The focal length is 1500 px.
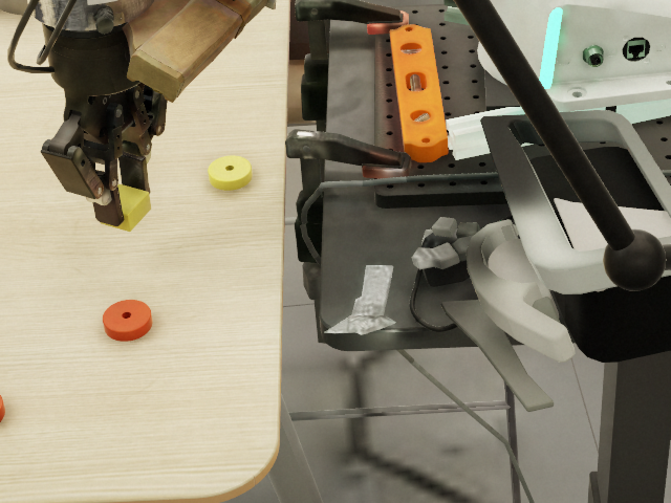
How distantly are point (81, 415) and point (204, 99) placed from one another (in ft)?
1.296

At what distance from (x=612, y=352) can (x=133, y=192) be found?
382 millimetres

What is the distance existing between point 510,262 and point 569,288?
8.4 cm

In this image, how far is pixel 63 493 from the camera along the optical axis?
0.996 metres

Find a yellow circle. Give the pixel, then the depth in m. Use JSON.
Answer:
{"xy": [226, 173], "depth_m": 1.243}

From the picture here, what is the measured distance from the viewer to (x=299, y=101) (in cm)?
181.1

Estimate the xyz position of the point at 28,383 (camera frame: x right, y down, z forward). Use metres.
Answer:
(-0.220, 0.094, 1.079)

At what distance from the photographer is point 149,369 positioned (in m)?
1.083

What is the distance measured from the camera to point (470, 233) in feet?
3.790

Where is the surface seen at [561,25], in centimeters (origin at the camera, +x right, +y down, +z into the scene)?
(18.5, -18.5, 122.9)

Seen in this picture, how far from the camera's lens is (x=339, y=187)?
4.034ft

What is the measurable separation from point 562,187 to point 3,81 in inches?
22.00

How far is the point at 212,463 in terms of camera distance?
1009 millimetres

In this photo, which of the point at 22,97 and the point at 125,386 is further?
the point at 22,97

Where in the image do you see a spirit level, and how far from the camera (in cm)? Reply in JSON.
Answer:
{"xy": [427, 105], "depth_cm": 128.6}

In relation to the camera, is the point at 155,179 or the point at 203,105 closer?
the point at 155,179

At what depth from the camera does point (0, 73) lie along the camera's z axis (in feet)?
4.598

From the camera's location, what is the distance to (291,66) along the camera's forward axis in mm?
1860

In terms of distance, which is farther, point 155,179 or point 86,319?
point 155,179
